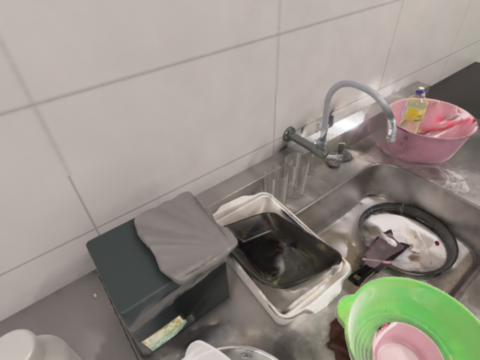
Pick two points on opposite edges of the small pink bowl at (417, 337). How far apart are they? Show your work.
Real size ≈ 11.1 cm
Edge pixels: (372, 340), (432, 340)
Size in pixels = 432 - 372 = 60 px
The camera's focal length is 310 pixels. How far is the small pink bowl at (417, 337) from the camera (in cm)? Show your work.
Distance = focal length × real size / size in pixels = 310 × 11.1 / 60 = 57.4 cm
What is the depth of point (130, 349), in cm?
63.9
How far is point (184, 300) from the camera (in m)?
0.612
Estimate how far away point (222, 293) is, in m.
0.696
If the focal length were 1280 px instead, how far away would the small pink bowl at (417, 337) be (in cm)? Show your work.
Distance = focal length × real size / size in pixels = 1280 × 11.1 / 60 = 236.8 cm
